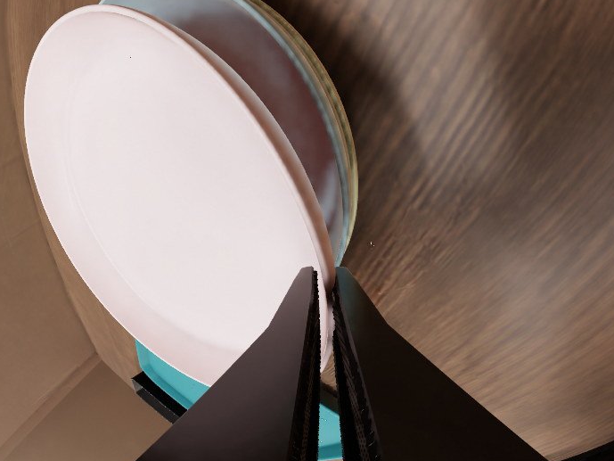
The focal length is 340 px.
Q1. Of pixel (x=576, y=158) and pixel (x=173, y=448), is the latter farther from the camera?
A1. no

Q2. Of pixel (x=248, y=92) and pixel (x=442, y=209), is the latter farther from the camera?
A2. yes

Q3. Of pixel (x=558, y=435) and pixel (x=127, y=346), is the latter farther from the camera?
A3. yes

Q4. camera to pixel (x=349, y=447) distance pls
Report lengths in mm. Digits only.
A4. 72

